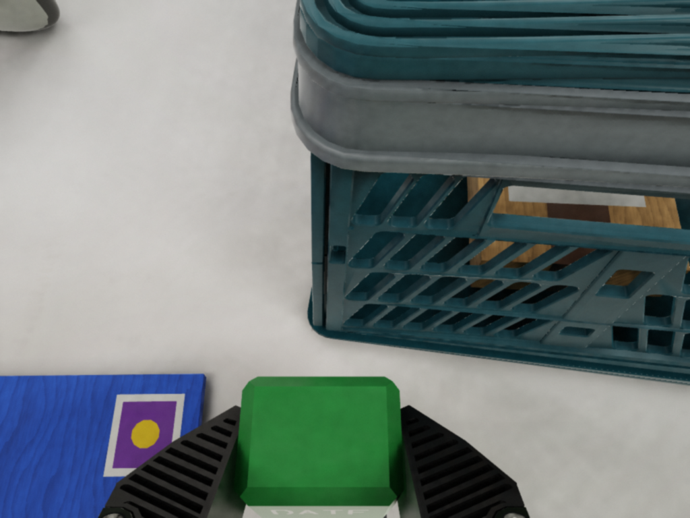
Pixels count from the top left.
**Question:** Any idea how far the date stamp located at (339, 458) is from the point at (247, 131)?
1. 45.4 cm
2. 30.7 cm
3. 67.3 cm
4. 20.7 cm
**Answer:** 4. 20.7 cm

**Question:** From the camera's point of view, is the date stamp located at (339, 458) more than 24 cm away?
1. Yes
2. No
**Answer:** 2. No

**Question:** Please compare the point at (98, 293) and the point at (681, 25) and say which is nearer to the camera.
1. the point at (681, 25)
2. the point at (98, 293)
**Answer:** 1. the point at (681, 25)

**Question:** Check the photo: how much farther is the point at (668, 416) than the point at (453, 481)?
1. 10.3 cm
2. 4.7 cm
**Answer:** 1. 10.3 cm

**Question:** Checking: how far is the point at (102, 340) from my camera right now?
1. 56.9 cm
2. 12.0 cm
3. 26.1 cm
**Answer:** 3. 26.1 cm

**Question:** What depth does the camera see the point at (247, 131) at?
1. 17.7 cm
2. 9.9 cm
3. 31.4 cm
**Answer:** 3. 31.4 cm

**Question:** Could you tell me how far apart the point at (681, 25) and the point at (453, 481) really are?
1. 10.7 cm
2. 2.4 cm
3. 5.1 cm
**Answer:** 1. 10.7 cm

